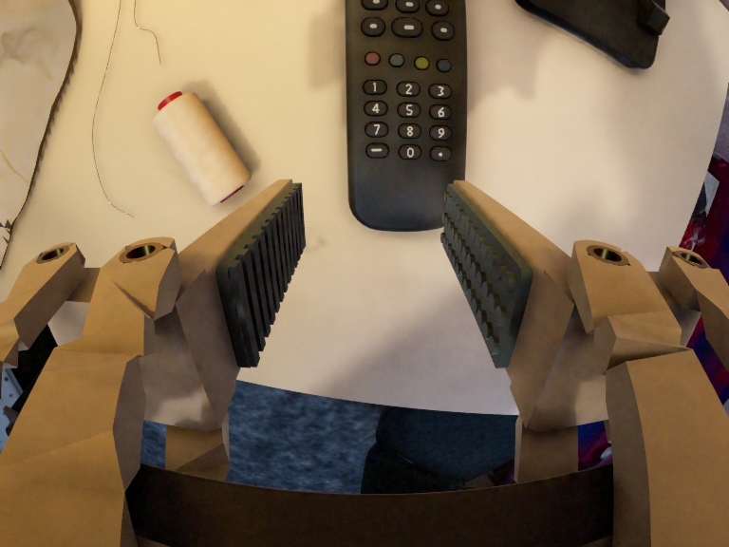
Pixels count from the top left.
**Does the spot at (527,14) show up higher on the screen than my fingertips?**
Yep.

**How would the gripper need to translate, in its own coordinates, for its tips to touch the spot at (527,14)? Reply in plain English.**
The displacement from the fingertips to the spot at (527,14) in the end-effector frame is 7.8 centimetres right, 8.6 centimetres up and 8.0 centimetres forward.

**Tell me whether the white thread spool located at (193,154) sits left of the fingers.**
Yep.

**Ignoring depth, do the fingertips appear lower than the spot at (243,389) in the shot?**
Nope.

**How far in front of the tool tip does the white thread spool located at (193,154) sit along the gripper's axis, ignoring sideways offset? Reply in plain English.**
Along where the gripper points, the separation between its tips and the white thread spool located at (193,154) is 4.9 centimetres.

